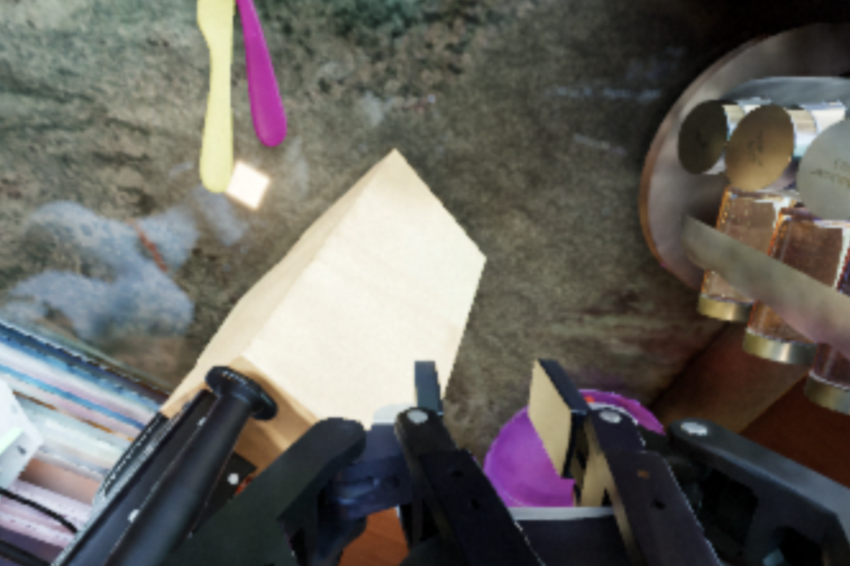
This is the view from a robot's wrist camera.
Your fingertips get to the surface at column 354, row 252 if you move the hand 0.05 m to the left, 0.02 m up and 0.13 m forward.
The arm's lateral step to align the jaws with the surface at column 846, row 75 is 0.28 m to the right.
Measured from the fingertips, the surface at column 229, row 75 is 0.31 m away.
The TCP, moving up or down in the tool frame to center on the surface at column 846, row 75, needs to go 0.12 m up.
